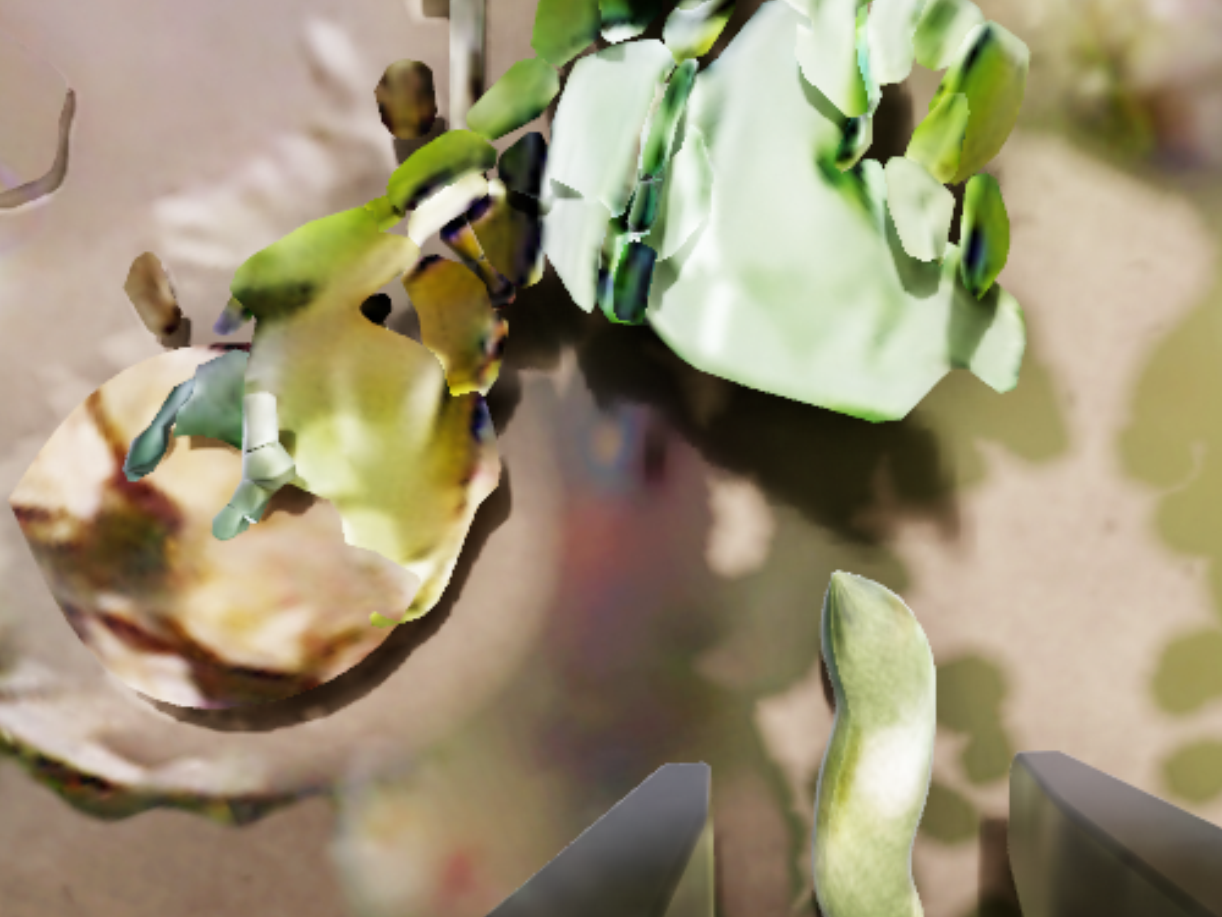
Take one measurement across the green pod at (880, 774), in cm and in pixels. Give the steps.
Real span ≈ 1.0 cm
Endpoints: (819, 773), (931, 776)
Span in the image = sqrt((931 - 819)^2 + (776 - 773)^2) = 112 px
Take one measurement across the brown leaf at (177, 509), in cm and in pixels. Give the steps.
Real span ≈ 3.2 cm
Endpoints: (93, 391), (307, 689)
Span in the image = sqrt((307 - 93)^2 + (689 - 391)^2) = 367 px
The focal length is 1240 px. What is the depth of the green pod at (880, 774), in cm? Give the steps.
Depth = focal length * real span / span in the image = 1240 * 1.0 / 112 = 11.1 cm
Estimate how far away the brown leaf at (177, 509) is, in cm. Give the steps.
Depth = focal length * real span / span in the image = 1240 * 3.2 / 367 = 10.8 cm
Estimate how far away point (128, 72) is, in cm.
10.4
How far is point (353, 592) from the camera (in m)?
0.109
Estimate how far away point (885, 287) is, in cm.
9.5
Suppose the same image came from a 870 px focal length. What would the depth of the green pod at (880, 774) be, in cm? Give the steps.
Depth = focal length * real span / span in the image = 870 * 1.0 / 112 = 7.8 cm
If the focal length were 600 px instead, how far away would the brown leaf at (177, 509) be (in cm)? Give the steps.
Depth = focal length * real span / span in the image = 600 * 3.2 / 367 = 5.2 cm
